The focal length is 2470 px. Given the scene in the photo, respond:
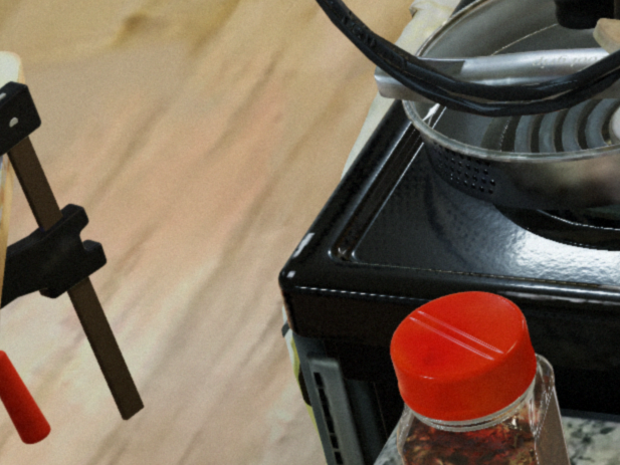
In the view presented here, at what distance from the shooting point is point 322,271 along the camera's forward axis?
3.858 feet

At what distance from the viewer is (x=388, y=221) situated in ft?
3.964

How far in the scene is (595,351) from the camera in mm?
1118

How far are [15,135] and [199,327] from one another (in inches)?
46.93

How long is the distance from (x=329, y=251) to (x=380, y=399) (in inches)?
3.08

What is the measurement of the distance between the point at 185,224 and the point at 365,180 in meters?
1.658

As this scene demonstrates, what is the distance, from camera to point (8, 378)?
156.7cm

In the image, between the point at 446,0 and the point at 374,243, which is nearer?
the point at 374,243

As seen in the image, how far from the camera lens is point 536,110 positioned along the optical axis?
859mm

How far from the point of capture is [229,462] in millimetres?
2513

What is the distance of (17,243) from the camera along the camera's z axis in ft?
5.128

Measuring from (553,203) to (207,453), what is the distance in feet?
4.616

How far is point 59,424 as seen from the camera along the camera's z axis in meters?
2.622

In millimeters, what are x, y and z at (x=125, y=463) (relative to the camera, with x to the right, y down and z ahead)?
(-191, 239, 2546)

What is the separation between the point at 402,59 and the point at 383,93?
23.3 centimetres

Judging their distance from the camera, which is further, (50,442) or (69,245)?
(50,442)

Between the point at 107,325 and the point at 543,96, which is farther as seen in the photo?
the point at 107,325

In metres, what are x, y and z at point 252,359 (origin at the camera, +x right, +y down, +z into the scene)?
(-0.061, 0.136, 2.645)

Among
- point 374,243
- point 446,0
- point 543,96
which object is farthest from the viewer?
point 446,0

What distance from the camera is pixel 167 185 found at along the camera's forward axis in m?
2.956

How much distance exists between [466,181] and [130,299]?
5.301 ft

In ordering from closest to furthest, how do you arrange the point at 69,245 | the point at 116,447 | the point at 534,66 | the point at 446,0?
the point at 534,66 < the point at 446,0 < the point at 69,245 < the point at 116,447

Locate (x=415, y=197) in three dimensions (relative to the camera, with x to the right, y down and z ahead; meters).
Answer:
(0.052, -0.017, 1.220)
